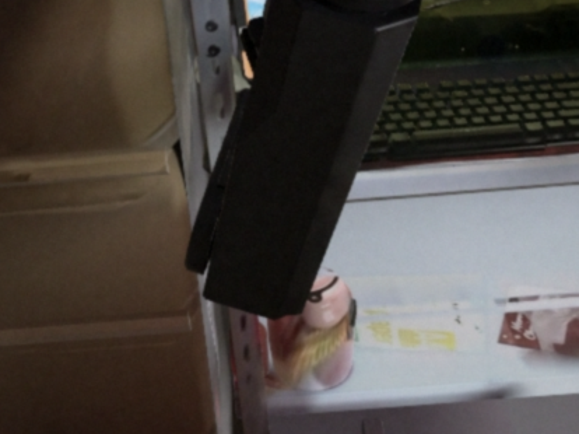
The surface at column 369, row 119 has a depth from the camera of 0.61 m.
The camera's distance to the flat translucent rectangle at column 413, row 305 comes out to 1.41 m.
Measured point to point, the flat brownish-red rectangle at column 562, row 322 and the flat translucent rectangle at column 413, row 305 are 0.21 m apart.
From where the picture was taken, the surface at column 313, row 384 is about 1.27 m away.
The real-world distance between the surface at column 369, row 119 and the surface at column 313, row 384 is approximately 0.71 m.
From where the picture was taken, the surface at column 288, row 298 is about 0.77 m away.
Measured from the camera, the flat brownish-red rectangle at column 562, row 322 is 1.37 m away.
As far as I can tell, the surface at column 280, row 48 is 0.57 m from the camera.
